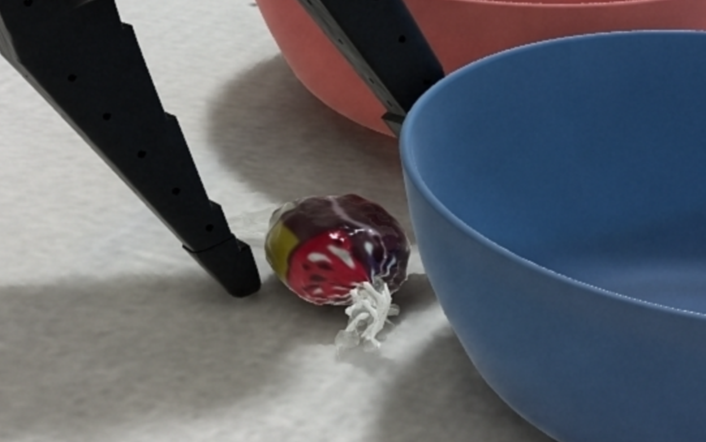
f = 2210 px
point-to-point distance the wrapped candy near (309, 261)–the spot at (211, 146) - 8.4 centimetres
point-to-point distance the spot at (197, 145)–the spot at (640, 24) - 10.4 centimetres
the wrapped candy near (309, 261) depth (from camera) - 42.1 centimetres
greater camera distance (the spot at (99, 136), the spot at (211, 146)) - the spot at (211, 146)
the spot at (504, 18) distance from viewpoint - 45.8 centimetres
the spot at (691, 211) z-depth - 45.0 centimetres
